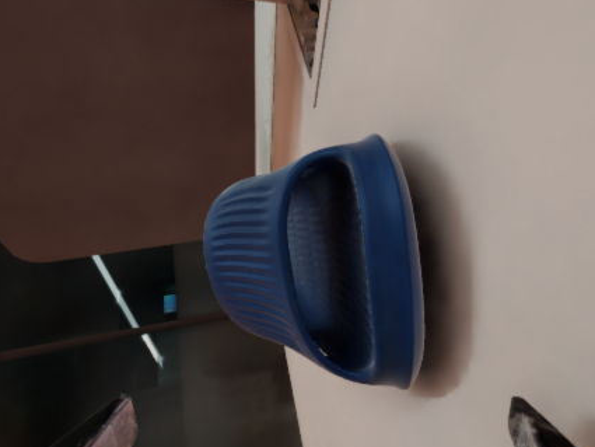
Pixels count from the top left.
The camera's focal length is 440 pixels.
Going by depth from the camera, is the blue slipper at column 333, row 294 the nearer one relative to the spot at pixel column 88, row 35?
Yes

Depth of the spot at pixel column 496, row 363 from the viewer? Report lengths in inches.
5.0 inches

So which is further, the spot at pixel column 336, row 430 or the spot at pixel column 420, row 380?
The spot at pixel column 336, row 430

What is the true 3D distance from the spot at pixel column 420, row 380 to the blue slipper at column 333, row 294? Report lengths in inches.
3.2 inches

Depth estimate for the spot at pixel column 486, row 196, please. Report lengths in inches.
4.8 inches

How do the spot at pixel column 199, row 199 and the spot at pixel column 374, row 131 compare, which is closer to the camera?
The spot at pixel column 374, row 131

